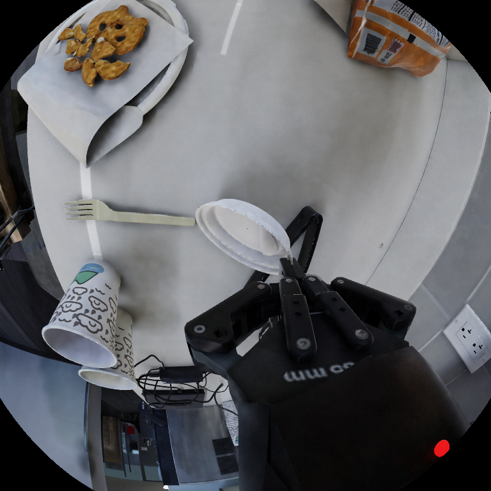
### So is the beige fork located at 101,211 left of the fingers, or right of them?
left

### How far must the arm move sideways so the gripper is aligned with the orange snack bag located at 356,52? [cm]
right: 8.8 centimeters

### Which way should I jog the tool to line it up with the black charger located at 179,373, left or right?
left

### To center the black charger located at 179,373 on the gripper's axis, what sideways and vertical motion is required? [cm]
left: 19.4 centimeters, down: 35.0 centimeters

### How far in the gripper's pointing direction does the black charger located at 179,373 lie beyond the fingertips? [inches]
approximately 4.9 inches

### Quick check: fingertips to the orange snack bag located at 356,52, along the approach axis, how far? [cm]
approximately 3.0 centimeters

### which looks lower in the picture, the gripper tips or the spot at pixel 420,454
the spot at pixel 420,454

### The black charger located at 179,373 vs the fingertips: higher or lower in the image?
lower

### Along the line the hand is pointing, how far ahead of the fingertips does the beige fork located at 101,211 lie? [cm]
approximately 2.2 centimeters

